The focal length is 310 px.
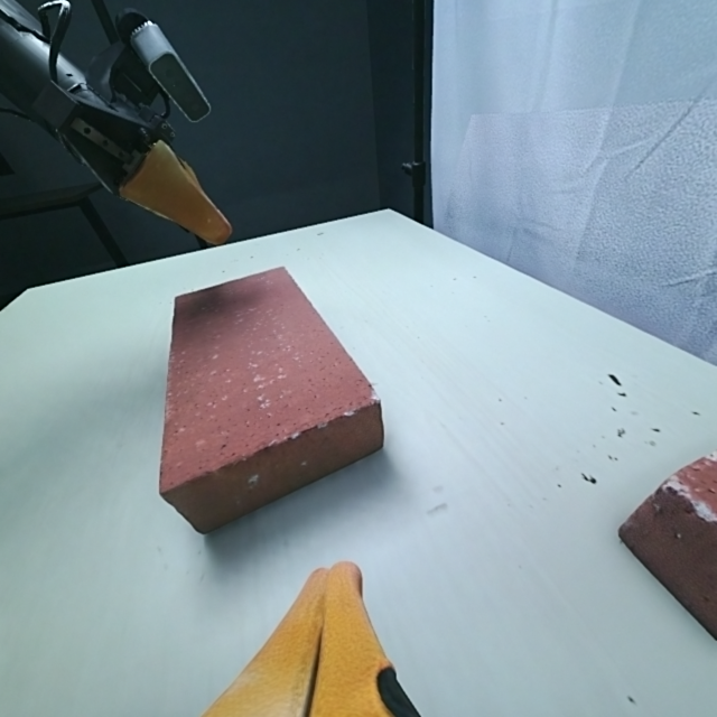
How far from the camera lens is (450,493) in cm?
17.7

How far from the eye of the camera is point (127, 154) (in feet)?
0.756

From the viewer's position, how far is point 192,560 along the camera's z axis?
165 mm

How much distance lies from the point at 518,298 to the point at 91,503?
40.2 centimetres

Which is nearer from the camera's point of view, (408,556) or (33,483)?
(408,556)

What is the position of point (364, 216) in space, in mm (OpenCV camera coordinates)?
(13, -300, 647)

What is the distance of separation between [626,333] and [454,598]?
0.263m

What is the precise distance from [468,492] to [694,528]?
8.8cm

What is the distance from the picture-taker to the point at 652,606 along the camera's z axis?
0.130 meters

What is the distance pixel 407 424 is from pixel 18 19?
0.418 m

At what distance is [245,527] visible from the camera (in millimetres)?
175

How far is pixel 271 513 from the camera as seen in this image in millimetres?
180

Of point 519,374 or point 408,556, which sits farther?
point 519,374

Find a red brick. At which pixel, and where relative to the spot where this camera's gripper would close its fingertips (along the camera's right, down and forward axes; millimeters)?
(258, 403), offset (-52, -42, 94)

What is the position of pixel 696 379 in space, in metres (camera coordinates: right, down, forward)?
(0.242, 0.015, 0.219)

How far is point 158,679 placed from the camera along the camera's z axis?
0.130 meters

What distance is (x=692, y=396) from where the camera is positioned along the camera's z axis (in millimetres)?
208

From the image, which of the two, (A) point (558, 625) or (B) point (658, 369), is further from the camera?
(B) point (658, 369)
